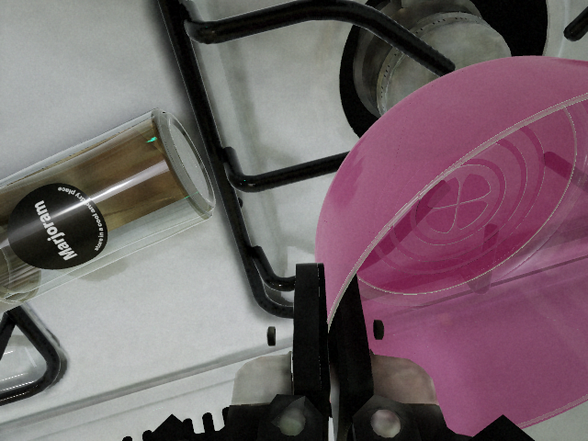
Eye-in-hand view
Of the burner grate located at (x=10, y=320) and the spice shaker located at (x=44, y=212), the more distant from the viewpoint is the burner grate.
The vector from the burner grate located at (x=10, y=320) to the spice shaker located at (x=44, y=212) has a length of 10.2 cm.
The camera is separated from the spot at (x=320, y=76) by 22.2 cm.
